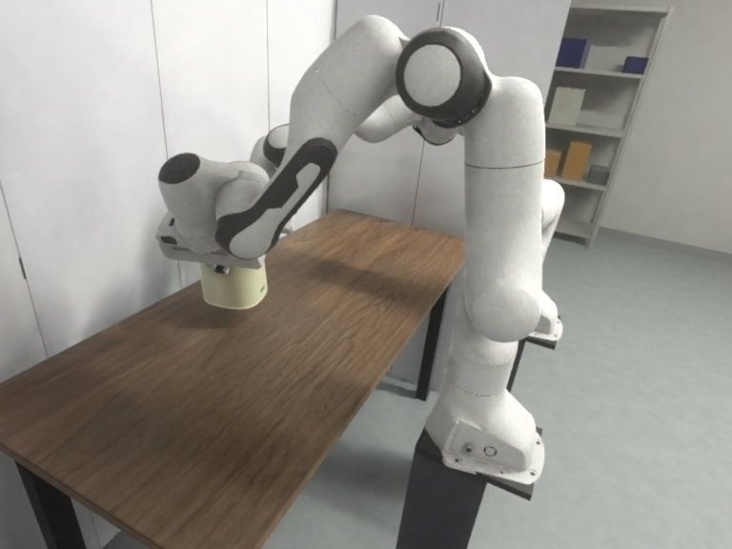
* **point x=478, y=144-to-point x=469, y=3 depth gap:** 81 cm
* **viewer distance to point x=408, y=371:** 207 cm
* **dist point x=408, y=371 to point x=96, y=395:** 145 cm
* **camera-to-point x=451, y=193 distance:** 167 cm
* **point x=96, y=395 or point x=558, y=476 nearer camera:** point x=96, y=395
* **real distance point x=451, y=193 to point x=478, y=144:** 109 cm
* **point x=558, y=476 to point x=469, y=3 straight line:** 168 cm
